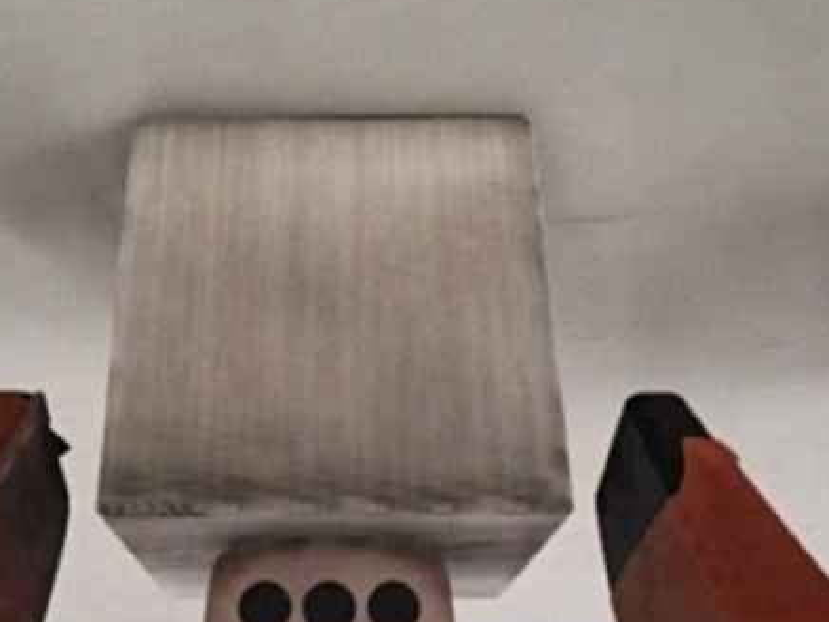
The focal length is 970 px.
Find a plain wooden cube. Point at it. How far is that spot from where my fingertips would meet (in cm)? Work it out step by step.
Where the fingertips would meet: at (329, 455), depth ≈ 12.0 cm
Plain wooden cube: at (253, 316), depth ≈ 10.5 cm
Forward = object depth - fingertip depth = 10.5 - 12.0 = -1.5 cm
Right of the fingertips ≈ -0.8 cm
Down from the fingertips ≈ -1.7 cm
Distance = sqrt(forward^2 + right^2 + down^2) = sqrt((-1.5)^2 + (-0.8)^2 + (-1.7)^2) = 2.4 cm
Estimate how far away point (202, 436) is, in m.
0.100
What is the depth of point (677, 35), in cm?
10.5
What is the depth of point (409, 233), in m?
0.110
